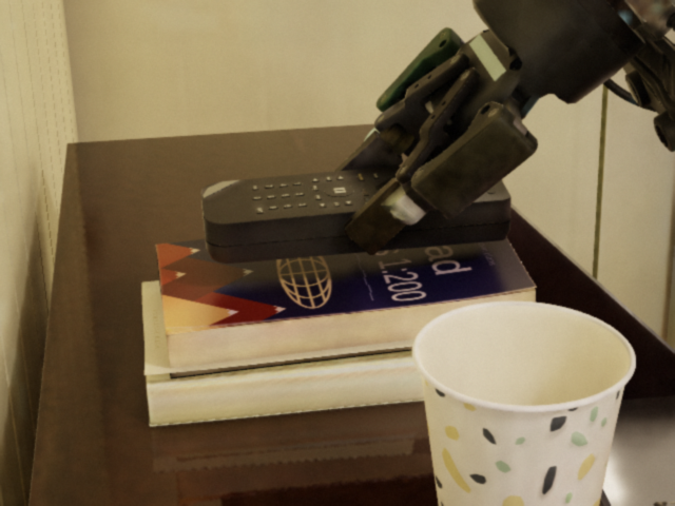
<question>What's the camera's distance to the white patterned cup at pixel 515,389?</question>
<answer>657 mm.</answer>
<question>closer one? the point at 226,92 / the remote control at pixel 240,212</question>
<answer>The remote control at pixel 240,212.</answer>
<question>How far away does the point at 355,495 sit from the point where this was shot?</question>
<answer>707 mm.</answer>
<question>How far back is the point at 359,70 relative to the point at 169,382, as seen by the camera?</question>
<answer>819 mm.</answer>
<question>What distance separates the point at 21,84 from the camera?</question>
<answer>1057 mm.</answer>
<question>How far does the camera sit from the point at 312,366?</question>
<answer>771 mm.</answer>
